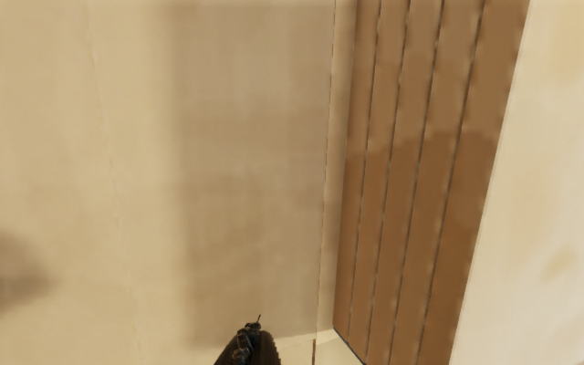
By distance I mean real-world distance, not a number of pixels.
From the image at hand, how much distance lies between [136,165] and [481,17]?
2.94 inches

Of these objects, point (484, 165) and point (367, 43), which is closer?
point (484, 165)

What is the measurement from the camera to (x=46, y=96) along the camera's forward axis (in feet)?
0.31

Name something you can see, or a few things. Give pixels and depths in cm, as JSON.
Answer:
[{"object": "brown rectangular slab", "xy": [393, 41], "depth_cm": 10.4}]

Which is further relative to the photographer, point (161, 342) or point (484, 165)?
point (161, 342)

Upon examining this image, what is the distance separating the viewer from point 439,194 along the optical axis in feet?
0.33

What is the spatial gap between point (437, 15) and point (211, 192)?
6.3 cm

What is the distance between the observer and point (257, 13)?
105 mm

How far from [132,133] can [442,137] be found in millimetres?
64

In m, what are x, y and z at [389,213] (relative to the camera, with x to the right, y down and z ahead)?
(0.023, 0.007, 0.117)

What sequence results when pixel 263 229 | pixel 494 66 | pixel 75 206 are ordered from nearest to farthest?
pixel 494 66 < pixel 75 206 < pixel 263 229

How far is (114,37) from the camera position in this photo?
9.6 cm

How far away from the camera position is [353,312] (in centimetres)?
14.2

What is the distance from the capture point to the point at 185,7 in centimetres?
9.9

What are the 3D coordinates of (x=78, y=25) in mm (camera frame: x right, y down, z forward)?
(-40, -29, 92)

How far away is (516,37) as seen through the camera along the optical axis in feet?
0.26

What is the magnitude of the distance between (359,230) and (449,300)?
3.4cm

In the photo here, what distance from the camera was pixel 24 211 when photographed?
102 millimetres
